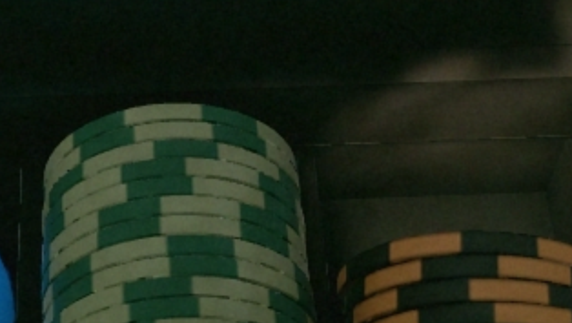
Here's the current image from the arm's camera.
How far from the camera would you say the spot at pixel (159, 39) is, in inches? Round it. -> 8 inches
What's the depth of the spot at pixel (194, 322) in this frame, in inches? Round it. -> 7 inches
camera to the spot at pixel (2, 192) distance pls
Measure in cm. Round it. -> 23 centimetres
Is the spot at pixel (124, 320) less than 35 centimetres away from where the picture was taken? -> Yep
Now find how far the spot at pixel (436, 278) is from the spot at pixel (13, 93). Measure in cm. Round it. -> 7 centimetres
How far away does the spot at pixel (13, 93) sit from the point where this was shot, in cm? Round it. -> 21 centimetres
